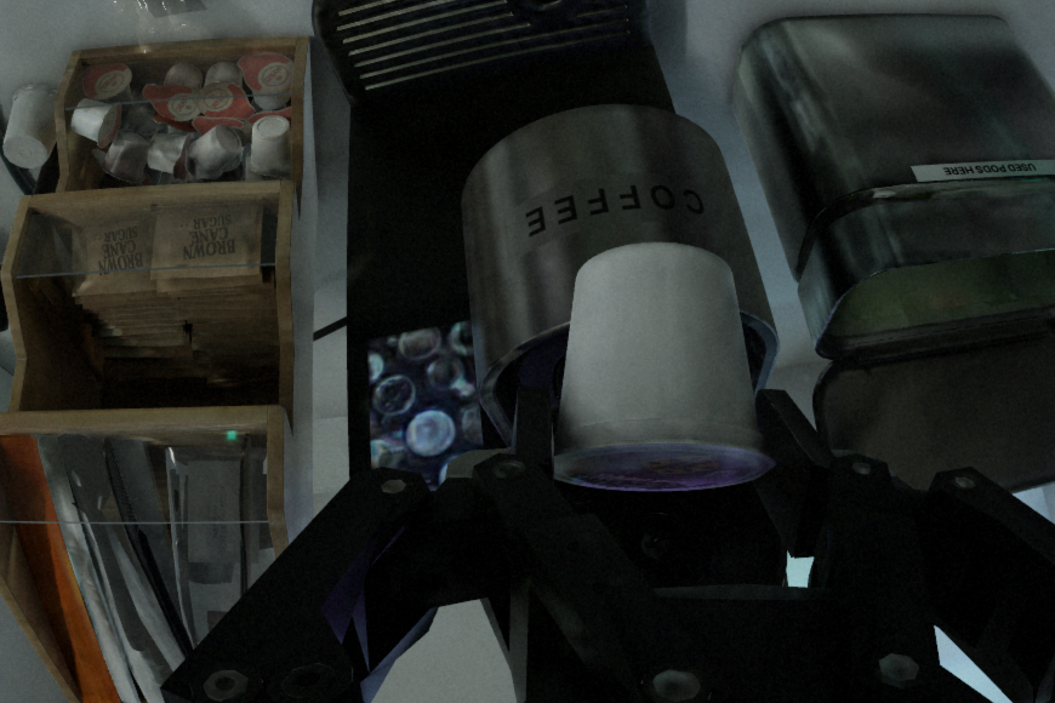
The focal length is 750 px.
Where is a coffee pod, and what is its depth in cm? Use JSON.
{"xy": [653, 327], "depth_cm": 14.5}
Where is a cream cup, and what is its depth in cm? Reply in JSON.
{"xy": [218, 154], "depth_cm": 45.5}
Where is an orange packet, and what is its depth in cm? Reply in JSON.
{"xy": [87, 649], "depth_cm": 37.9}
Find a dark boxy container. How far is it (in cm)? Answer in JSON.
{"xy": [952, 290], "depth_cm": 47.5}
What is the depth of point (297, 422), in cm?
40.7
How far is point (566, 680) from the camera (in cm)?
8.3
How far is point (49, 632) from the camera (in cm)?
36.7
